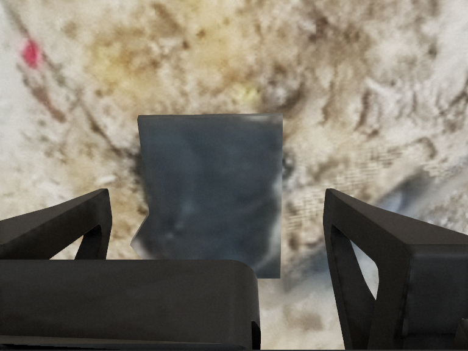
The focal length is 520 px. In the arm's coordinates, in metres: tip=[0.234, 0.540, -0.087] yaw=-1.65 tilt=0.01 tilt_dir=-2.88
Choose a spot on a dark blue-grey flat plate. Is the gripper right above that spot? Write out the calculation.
Dark blue-grey flat plate: at (196, 211)
Going straight down, the gripper lands at: (218, 190)
Offset right in the picture ≈ -0.008 m
Offset up in the picture ≈ -0.009 m
Picture right, in the arm's axes = (cos(yaw), sin(yaw)) = (cos(-1.65), sin(-1.65)) = (-0.079, -0.997)
Picture up, in the arm's axes = (-sin(yaw), cos(yaw)) = (0.997, -0.079)
Move = offset right × picture right + offset up × picture up = -0.008 × (-0.079, -0.997) + (-0.009) × (0.997, -0.079) = (-0.008, 0.009) m
Target = tip + move = (0.234, 0.540) + (-0.008, 0.009) = (0.226, 0.549) m
Distance to move = √((-0.008)² + 0.009²) = 0.012 m
Lined up (within 0.02 m)? 0.012 < 0.02, so yes
